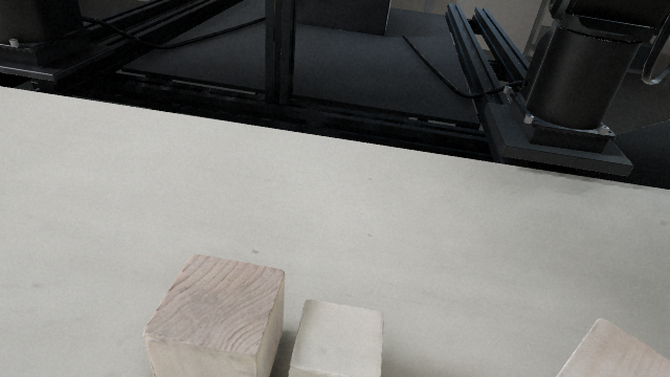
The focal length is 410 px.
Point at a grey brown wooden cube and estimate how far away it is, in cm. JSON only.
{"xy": [216, 313], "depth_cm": 18.2}
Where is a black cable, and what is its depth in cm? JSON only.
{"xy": [474, 96], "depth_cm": 56.9}
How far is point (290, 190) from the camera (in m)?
0.35
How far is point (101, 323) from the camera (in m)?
0.23
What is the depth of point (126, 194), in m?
0.32
